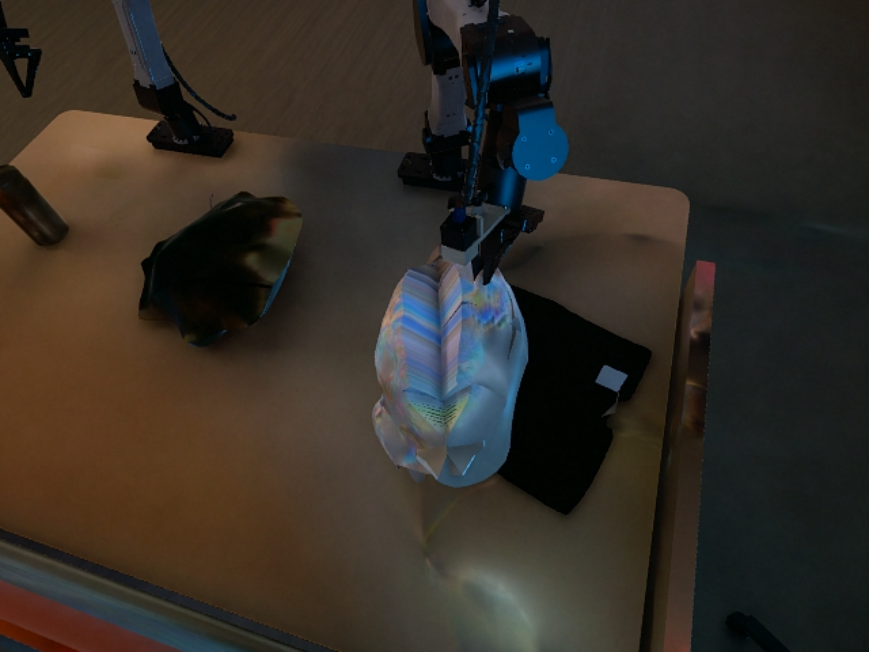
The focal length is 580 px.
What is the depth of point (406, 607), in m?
0.760
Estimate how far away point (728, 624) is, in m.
1.322
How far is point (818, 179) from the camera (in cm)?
207.7
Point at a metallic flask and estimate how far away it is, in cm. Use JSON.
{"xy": [48, 228], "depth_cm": 117.8}
